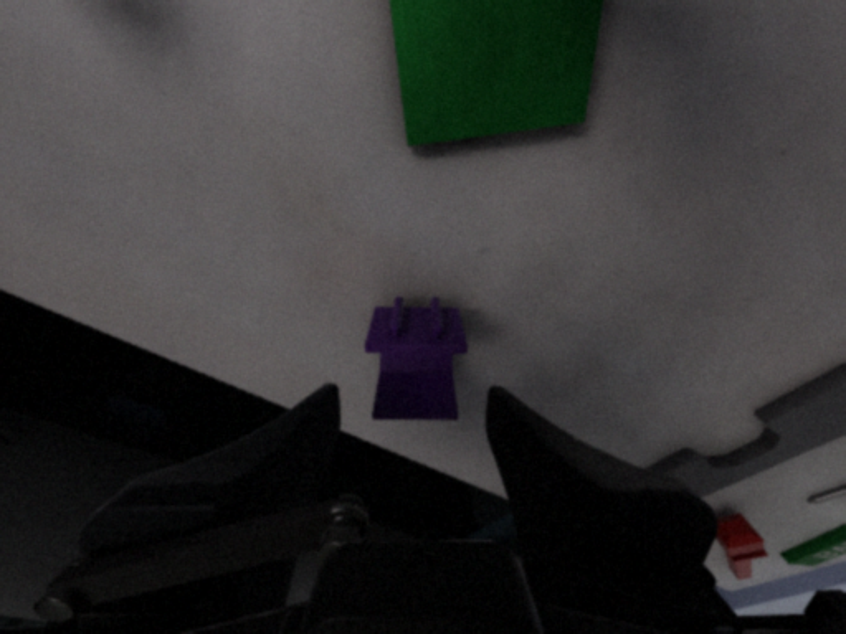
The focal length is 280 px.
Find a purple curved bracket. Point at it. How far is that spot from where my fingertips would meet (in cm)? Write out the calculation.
Where the fingertips would meet: pixel (413, 405), depth ~ 12.2 cm
Purple curved bracket: pixel (420, 388), depth ~ 14.2 cm
Ahead = object depth - fingertip depth = 14.2 - 12.2 = 2.0 cm
Right of the fingertips ~ 0.3 cm
Down from the fingertips ~ -0.1 cm
Straight-line distance = sqrt(ahead**2 + right**2 + down**2) = sqrt(2.0**2 + 0.3**2 + (-0.1)**2) = 2.0 cm
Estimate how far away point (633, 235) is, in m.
0.13
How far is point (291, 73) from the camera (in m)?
0.10
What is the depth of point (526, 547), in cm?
8.1
